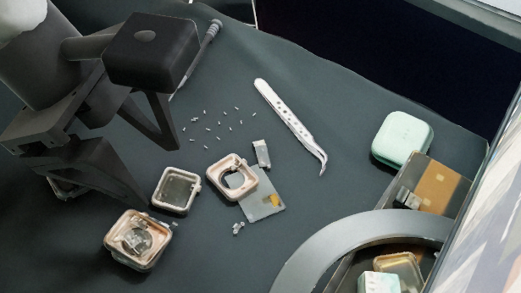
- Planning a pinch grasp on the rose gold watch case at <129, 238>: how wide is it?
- About 44 mm
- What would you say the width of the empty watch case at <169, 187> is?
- About 33 mm
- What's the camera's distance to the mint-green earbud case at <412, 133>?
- About 520 mm
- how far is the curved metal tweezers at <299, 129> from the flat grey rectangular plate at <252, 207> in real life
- About 91 mm
